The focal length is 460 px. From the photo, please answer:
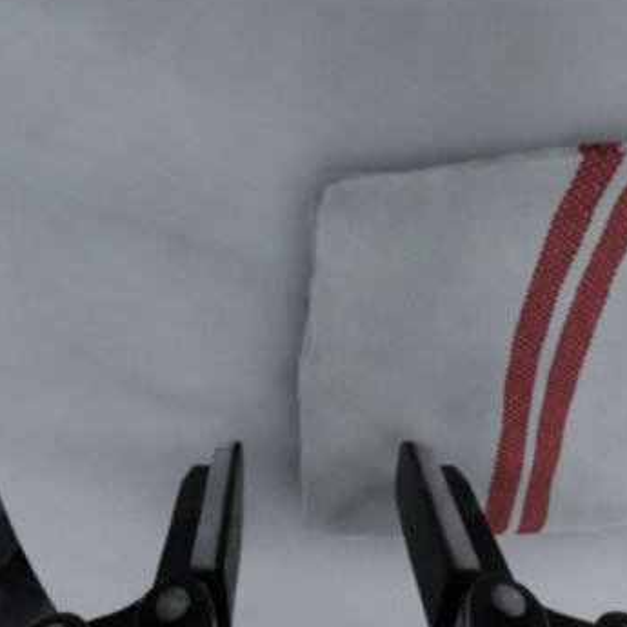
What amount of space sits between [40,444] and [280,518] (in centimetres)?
9.8

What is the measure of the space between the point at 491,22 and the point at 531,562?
20.8 centimetres

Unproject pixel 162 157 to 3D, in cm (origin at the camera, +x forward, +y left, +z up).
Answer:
(12.3, 4.2, 4.2)

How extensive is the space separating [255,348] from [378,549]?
11.3cm

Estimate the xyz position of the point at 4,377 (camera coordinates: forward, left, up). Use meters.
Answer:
(0.152, 0.108, -0.022)

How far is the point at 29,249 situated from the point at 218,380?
70 mm

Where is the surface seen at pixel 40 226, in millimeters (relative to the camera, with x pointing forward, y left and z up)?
(129, 80, 25)

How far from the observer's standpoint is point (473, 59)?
117mm

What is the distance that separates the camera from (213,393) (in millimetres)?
159

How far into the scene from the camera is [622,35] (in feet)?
0.384

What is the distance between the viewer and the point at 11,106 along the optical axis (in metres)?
0.115

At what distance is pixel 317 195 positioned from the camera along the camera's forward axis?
12.5 cm

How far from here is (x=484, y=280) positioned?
0.453ft

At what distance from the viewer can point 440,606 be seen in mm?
90

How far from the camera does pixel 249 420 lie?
165 millimetres

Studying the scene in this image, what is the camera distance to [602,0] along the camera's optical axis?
0.114 meters
